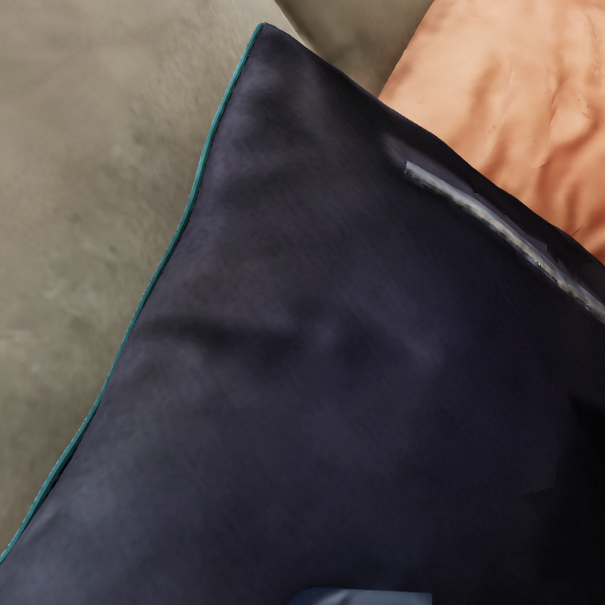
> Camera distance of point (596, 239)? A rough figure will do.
around 22 inches
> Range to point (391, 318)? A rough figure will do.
around 13 inches
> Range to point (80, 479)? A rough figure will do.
around 11 inches
